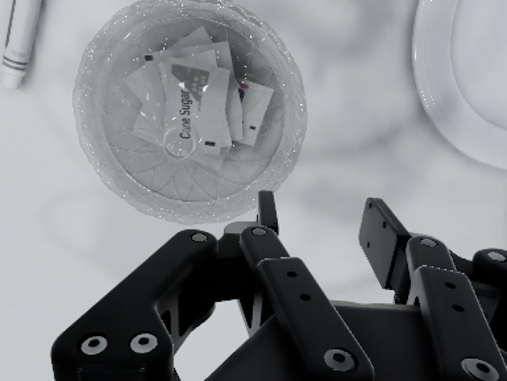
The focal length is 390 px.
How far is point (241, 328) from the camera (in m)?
0.34
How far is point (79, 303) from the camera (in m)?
0.34
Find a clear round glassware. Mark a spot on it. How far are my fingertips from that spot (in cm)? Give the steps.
Where the fingertips would meet: pixel (316, 212), depth ≈ 17.1 cm
Clear round glassware: pixel (177, 141), depth ≈ 16.5 cm
Ahead = object depth - fingertip depth = 16.5 - 17.1 = -0.6 cm
Right of the fingertips ≈ -6.0 cm
Down from the fingertips ≈ -3.1 cm
Distance = √(ahead² + right² + down²) = √((-0.6)² + (-6.0)² + (-3.1)²) = 6.8 cm
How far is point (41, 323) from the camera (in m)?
0.35
